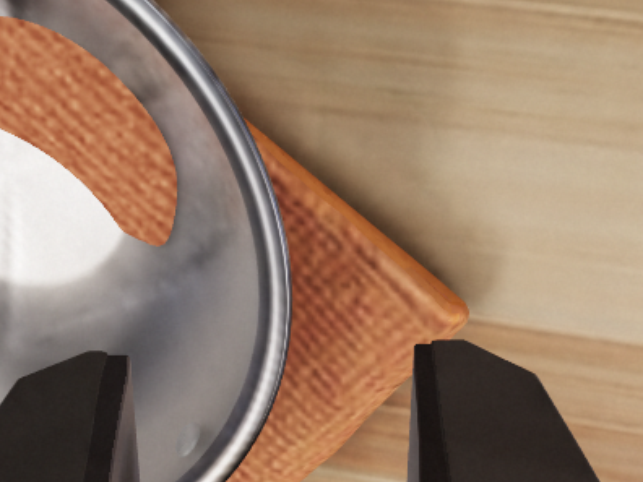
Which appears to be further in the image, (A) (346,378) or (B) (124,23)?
(A) (346,378)

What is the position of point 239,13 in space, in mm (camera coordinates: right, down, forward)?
(-11, -31, 198)

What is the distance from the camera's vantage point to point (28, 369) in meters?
0.218

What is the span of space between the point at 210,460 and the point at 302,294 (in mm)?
28

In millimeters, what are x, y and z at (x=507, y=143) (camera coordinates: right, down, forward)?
(25, -13, 198)

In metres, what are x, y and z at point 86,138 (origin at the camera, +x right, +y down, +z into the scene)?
(-0.032, -0.014, 0.202)

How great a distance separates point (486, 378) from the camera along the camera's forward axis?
14.1 centimetres

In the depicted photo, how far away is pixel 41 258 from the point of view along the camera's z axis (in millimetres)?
214

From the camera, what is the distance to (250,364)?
0.183m

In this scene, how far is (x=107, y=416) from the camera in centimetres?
13.6

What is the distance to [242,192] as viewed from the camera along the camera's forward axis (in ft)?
0.563

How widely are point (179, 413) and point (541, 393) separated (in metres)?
0.078

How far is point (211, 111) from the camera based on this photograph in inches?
6.56

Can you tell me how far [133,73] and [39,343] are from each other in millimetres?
47

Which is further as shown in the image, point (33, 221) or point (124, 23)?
point (33, 221)

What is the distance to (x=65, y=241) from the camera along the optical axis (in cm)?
21.2

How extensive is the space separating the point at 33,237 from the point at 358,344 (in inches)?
1.96

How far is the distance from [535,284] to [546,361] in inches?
0.50

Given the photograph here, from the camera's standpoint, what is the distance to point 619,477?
0.219 m

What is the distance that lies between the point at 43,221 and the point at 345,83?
0.160ft
